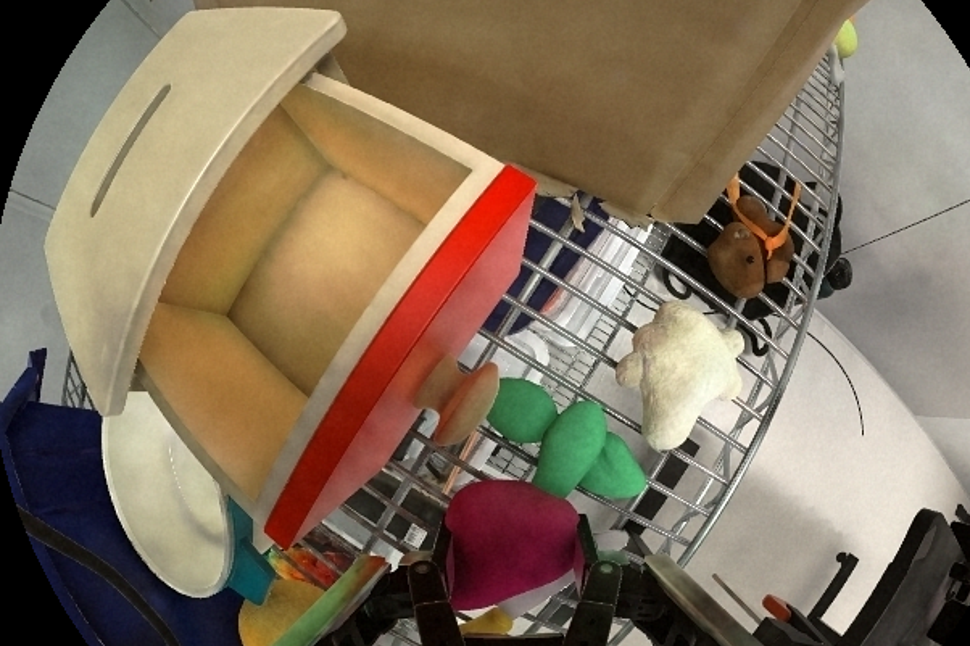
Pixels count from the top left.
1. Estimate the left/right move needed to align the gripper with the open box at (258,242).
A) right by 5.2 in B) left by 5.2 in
B) left by 5.2 in
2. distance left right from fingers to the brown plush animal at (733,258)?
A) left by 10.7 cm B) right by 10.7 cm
B) right by 10.7 cm
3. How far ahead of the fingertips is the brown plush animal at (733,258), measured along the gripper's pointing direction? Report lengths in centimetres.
1.0 cm
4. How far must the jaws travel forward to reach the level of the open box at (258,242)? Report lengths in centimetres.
0.8 cm
